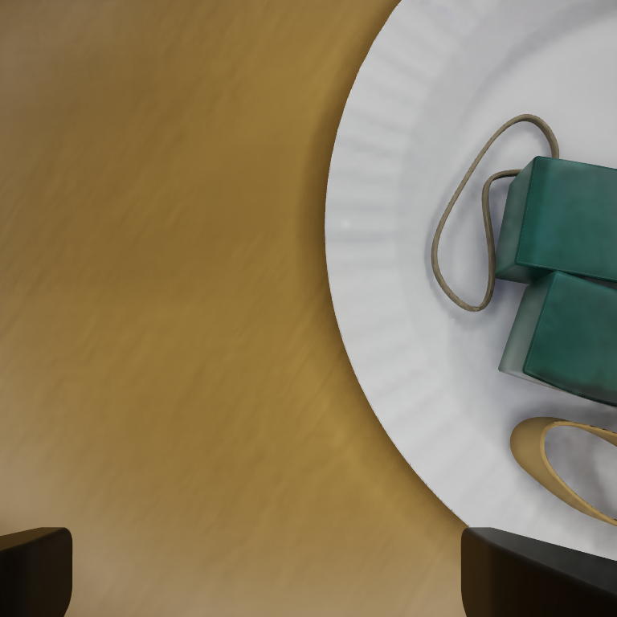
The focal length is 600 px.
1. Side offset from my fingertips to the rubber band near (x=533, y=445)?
6.8 cm right
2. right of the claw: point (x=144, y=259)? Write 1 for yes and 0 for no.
0
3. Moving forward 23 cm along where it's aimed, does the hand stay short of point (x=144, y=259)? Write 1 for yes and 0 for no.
0
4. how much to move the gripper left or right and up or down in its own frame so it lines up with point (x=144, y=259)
4.7 cm left and 5.4 cm up
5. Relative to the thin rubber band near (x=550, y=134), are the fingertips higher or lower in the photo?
lower
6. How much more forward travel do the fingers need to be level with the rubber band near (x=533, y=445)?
approx. 8.2 cm
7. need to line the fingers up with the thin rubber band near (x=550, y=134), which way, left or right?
right
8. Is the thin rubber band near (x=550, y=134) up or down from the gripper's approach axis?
up
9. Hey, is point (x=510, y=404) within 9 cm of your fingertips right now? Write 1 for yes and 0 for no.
0
